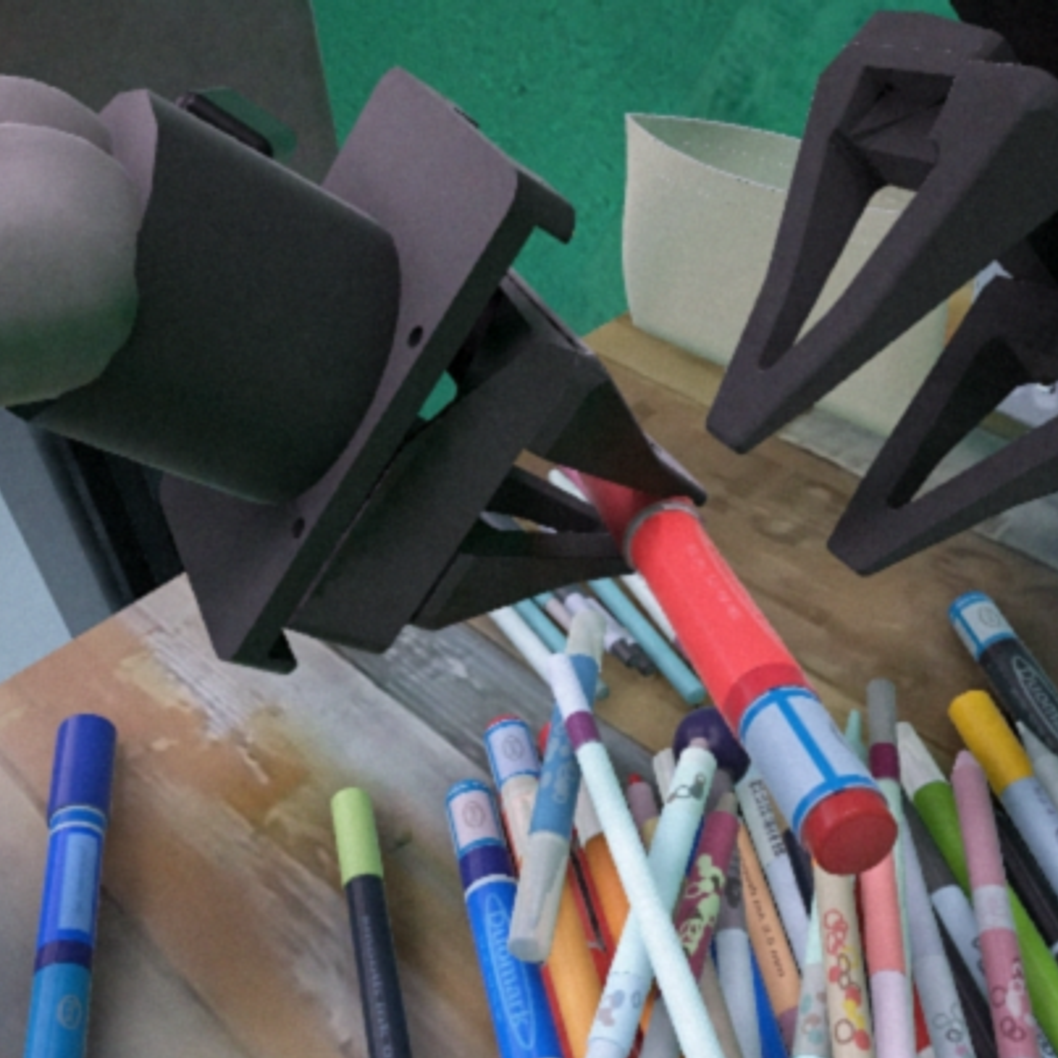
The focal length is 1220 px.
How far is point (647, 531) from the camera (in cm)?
26.4
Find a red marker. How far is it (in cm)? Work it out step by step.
Pixel: (670, 557)
Edges: (704, 685), (779, 635)
Apparent size = √((779 - 704)² + (685 - 635)²) = 90 px
Actual size ≈ 1.7 cm
Distance = focal length × actual size / apparent size = 1220 × 1.7 / 90 = 23.0 cm
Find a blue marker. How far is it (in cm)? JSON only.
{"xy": [93, 788], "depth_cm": 40.1}
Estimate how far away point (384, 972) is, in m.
0.348
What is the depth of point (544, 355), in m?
0.208
